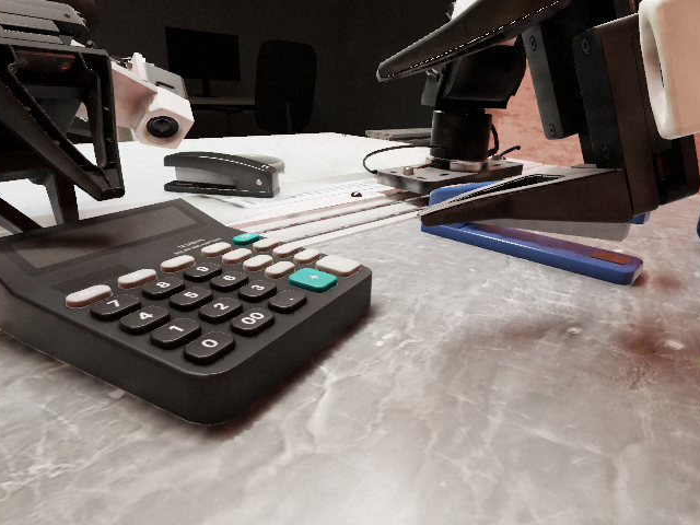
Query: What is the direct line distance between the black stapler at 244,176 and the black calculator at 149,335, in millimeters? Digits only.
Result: 284
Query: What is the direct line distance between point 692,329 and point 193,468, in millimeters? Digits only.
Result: 232
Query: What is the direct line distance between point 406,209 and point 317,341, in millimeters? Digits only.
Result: 260
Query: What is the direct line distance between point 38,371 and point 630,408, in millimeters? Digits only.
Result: 218
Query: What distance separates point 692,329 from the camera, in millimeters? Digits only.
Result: 220
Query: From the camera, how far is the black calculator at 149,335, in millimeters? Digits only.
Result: 164
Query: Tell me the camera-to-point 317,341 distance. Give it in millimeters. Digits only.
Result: 194
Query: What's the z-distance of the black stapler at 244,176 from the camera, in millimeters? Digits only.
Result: 427
